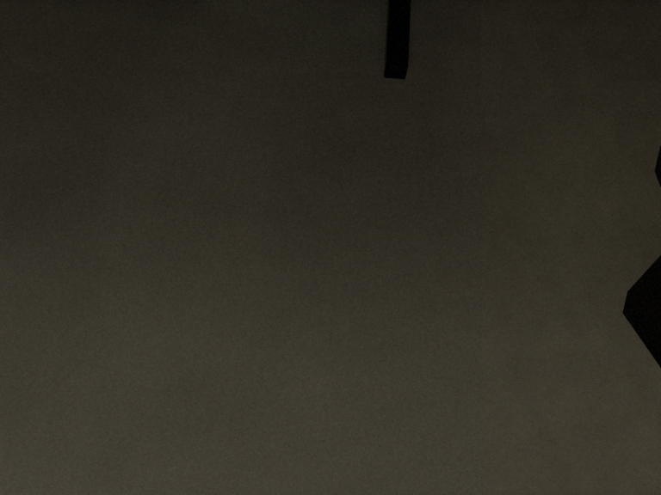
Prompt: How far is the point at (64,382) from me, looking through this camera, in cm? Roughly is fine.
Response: ~88 cm

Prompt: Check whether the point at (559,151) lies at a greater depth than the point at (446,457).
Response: yes

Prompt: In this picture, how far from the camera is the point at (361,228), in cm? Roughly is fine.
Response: ~97 cm

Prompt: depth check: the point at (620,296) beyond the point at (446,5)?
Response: no

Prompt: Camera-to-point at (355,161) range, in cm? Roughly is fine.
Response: ~100 cm

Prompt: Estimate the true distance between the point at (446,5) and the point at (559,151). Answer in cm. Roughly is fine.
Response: ~27 cm

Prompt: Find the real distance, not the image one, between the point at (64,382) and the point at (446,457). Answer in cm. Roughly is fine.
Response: ~44 cm

